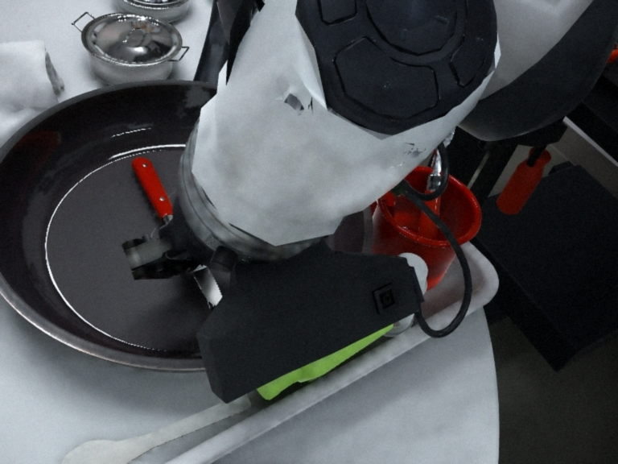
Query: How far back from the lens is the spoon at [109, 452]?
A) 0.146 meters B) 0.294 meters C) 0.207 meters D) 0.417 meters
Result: D)
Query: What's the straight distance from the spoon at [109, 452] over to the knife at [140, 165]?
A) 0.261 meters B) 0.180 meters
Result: A)
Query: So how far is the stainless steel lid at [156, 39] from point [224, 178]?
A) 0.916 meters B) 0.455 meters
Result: B)
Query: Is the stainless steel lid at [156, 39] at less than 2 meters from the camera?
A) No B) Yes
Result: B)
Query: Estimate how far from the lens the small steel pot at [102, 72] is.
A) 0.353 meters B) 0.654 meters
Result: B)
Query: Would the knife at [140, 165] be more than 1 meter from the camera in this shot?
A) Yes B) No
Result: B)
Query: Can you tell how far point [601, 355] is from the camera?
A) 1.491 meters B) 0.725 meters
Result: A)
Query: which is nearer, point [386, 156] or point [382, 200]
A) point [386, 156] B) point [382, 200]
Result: A)
